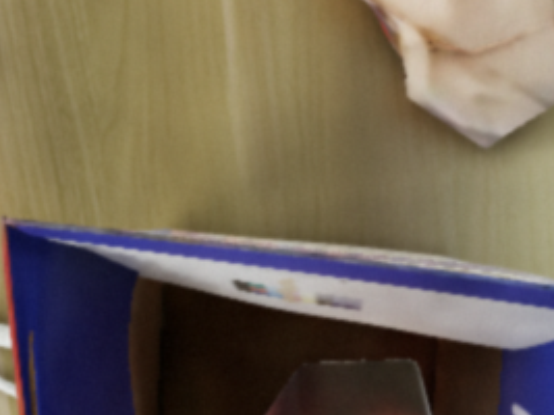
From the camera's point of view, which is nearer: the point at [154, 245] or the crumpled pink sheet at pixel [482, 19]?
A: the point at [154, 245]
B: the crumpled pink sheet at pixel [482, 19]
A
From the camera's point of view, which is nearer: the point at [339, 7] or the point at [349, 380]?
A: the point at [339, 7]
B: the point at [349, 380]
B
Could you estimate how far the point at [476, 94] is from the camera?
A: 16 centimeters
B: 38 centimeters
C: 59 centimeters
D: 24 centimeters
B
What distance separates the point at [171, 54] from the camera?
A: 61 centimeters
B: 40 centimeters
B
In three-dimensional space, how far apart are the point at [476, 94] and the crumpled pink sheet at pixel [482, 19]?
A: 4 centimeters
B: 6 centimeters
A
